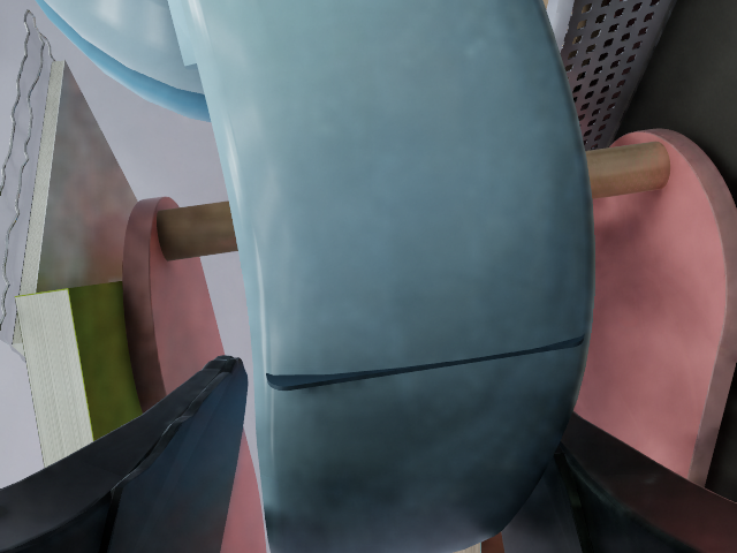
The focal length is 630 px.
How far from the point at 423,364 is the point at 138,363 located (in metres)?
0.296

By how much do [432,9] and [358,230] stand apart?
2.3cm

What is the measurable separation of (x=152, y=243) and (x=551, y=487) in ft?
1.014

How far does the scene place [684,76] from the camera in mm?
413

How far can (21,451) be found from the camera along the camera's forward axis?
711 millimetres

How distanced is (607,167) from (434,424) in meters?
0.360

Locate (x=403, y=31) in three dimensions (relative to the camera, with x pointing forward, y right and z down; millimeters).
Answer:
(62, 3, -24)

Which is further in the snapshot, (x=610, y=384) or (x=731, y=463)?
(x=610, y=384)

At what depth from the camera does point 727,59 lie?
0.371 meters

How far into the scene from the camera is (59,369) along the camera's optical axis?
27.0 centimetres

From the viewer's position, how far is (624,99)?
0.471m

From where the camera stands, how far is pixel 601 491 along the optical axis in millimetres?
80

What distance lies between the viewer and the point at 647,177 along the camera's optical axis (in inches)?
15.78

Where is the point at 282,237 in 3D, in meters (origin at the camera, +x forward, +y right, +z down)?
(0.064, -0.009, -0.004)

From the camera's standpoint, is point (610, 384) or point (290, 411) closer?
point (290, 411)

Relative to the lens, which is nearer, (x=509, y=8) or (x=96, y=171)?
(x=509, y=8)

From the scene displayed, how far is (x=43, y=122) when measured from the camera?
344 millimetres
